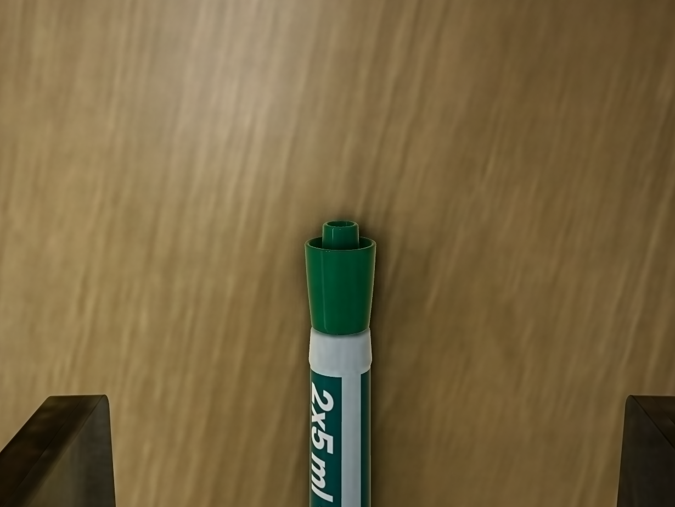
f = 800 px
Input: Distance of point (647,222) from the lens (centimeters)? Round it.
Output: Roughly 22 centimeters
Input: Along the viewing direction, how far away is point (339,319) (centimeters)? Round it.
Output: Roughly 21 centimeters
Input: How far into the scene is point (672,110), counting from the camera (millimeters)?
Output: Roughly 215 millimeters
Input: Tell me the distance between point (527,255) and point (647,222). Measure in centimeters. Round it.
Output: Roughly 3 centimeters
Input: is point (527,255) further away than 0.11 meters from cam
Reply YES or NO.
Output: YES
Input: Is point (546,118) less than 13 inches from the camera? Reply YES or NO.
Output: YES
